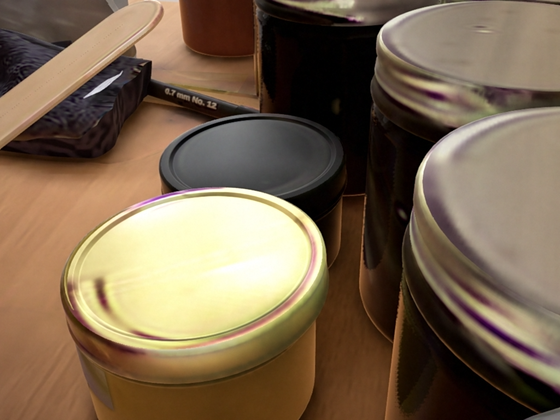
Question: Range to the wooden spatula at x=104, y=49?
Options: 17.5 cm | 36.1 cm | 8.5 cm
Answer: 17.5 cm

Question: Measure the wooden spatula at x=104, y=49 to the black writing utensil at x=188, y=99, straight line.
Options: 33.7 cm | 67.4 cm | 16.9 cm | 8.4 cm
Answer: 16.9 cm

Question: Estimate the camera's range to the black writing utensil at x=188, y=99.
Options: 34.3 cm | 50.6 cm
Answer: 34.3 cm

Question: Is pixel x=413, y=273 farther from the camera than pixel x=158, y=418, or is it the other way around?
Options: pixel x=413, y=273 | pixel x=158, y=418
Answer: pixel x=158, y=418

